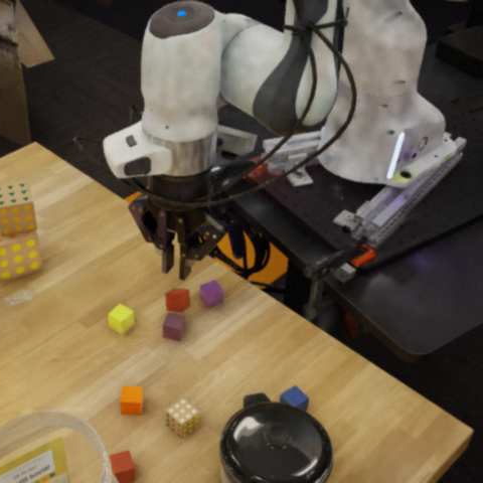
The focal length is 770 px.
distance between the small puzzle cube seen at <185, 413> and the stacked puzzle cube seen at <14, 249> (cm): 37.0
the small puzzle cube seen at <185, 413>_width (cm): 4.2
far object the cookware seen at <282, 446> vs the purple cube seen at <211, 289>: purple cube
